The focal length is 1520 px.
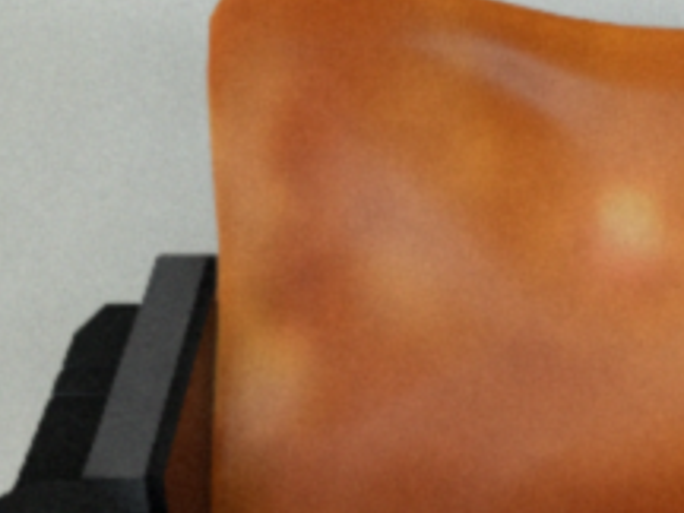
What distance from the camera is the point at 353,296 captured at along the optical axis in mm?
147

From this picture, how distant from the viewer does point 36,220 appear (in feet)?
0.807

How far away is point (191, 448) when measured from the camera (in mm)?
136

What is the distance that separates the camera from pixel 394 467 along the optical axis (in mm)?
146

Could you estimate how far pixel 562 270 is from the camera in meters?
0.145

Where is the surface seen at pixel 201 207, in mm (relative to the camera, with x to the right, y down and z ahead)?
(-22, -8, 243)

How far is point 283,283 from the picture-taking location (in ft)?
0.481

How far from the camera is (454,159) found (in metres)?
0.146

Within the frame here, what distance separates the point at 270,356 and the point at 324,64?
28 millimetres

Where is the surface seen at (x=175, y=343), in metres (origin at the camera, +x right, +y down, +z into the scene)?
(-0.015, 0.008, 0.140)

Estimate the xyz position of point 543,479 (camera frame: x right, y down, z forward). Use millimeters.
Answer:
(19, 22, 145)

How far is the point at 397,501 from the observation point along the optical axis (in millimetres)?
146

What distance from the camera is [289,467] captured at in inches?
5.76
